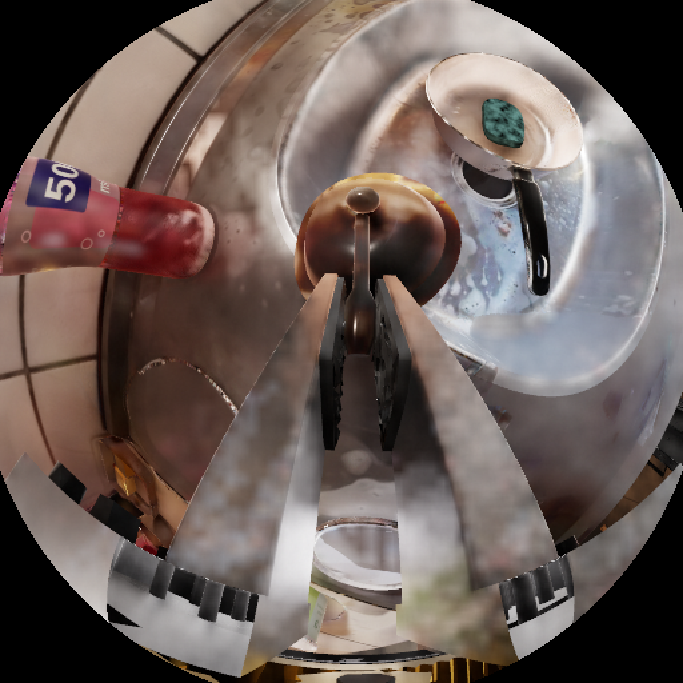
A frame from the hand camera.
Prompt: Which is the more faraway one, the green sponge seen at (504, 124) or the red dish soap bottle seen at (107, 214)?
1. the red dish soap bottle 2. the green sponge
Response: 2

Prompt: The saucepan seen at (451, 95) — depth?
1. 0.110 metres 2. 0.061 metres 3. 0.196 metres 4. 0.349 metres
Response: 3

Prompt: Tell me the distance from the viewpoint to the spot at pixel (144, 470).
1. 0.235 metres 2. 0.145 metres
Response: 1

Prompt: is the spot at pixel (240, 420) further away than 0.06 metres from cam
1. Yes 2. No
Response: 2

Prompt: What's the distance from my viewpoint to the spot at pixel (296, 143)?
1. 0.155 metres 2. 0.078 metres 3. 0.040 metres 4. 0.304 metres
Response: 1

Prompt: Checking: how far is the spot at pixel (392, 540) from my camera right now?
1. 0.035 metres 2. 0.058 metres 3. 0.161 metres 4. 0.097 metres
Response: 3

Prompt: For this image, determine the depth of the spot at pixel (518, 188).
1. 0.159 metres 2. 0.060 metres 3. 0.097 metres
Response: 1

